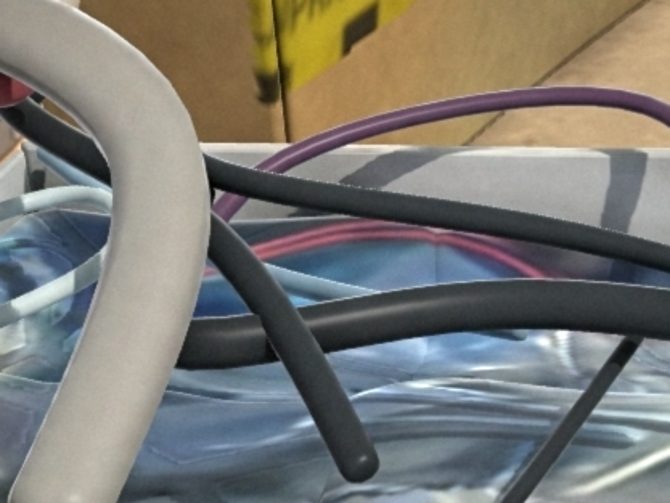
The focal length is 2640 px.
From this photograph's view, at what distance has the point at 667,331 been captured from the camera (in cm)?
26.8

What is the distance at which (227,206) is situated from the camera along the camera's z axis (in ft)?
1.124

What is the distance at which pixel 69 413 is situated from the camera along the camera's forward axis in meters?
0.239

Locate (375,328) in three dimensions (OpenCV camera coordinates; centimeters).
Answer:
(0.4, 0.8, 27.2)

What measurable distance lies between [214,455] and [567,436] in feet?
0.170

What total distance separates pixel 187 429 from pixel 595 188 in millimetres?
78

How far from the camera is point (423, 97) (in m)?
0.457

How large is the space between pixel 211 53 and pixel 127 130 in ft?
0.539

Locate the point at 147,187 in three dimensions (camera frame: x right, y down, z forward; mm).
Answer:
(-18, -6, 255)

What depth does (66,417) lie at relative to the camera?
239 mm

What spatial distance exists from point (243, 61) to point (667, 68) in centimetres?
10.9

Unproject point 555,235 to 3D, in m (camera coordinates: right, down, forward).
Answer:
(0.023, -0.002, 0.278)

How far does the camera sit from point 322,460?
29.2 cm

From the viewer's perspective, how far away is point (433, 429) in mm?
293

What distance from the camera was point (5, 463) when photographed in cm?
30.5

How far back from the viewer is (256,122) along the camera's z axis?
16.70 inches

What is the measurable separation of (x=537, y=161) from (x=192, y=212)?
113 mm
